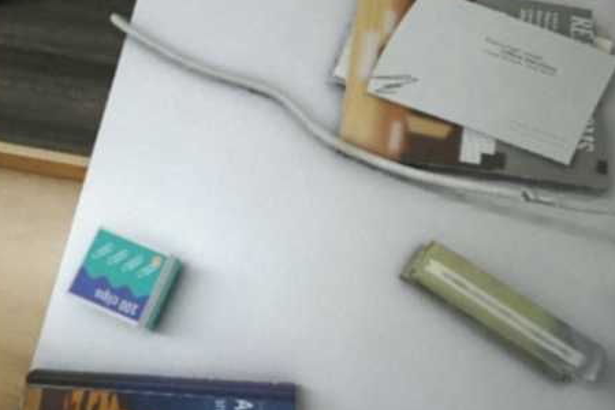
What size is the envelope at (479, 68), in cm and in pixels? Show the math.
Real span ~ 21.9 cm
Edges: (392, 36), (592, 110)
Span in pixels = sqrt((592 - 392)**2 + (110 - 36)**2) = 213 px
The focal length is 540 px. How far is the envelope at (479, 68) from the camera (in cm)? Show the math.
Distance from the camera = focal length * real span / span in pixels = 540 * 21.9 / 213 = 55.5 cm
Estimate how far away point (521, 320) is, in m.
0.473
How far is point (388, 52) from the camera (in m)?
0.578
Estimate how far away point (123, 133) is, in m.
0.586
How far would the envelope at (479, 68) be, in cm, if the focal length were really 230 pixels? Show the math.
Distance from the camera = focal length * real span / span in pixels = 230 * 21.9 / 213 = 23.6 cm
